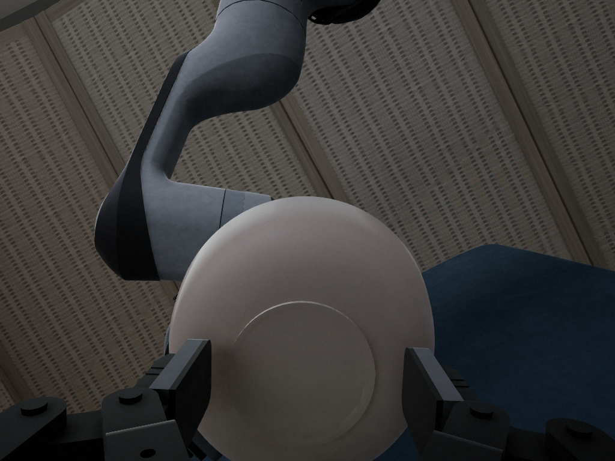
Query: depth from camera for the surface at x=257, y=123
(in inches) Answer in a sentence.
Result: The surface at x=257, y=123 lies at roughly 48 inches from the camera.
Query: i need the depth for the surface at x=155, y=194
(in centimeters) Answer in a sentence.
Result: Measured from the camera, the surface at x=155, y=194 is 41 centimeters away.
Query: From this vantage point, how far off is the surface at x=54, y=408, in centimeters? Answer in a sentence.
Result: From the lens, the surface at x=54, y=408 is about 10 centimeters away.
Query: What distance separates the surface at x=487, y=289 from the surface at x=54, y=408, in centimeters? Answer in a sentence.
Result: Between the surface at x=487, y=289 and the surface at x=54, y=408, the distance is 63 centimeters.
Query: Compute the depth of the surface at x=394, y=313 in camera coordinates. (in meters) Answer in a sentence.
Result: From where the picture was taken, the surface at x=394, y=313 is about 0.16 meters away.
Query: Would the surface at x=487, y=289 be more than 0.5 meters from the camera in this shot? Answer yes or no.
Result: yes
